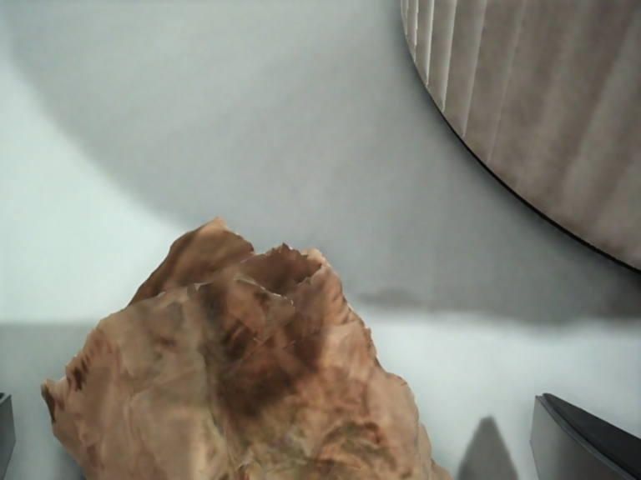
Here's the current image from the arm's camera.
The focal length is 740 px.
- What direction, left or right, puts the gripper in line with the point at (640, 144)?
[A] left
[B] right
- B
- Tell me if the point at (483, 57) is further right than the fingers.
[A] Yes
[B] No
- A
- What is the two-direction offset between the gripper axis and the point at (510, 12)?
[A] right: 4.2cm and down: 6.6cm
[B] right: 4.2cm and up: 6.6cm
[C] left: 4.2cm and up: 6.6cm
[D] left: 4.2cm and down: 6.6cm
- B
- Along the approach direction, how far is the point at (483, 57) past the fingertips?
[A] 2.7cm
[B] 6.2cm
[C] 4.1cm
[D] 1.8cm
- C
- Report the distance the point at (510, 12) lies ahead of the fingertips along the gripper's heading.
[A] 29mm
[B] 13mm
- A
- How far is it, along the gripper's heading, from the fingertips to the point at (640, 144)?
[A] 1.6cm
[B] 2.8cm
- A
